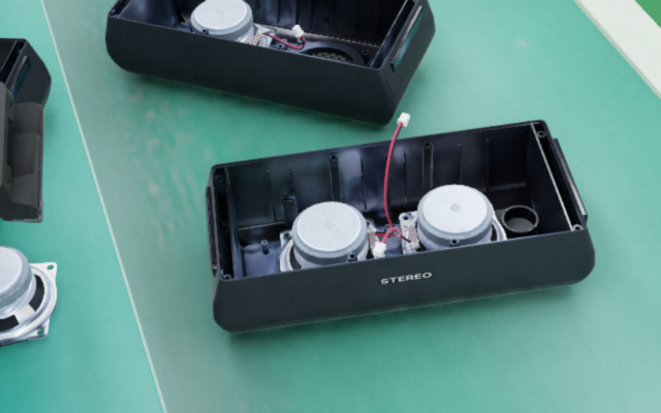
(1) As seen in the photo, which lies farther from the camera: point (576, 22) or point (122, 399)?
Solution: That would be point (576, 22).
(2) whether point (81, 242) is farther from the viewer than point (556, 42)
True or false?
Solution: False.
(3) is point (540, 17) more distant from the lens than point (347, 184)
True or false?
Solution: True.
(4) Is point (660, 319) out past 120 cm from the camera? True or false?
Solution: False.
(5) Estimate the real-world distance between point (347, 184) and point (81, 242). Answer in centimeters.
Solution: approx 18.5 cm
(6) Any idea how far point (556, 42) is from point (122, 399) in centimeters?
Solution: Approximately 43.4 cm.
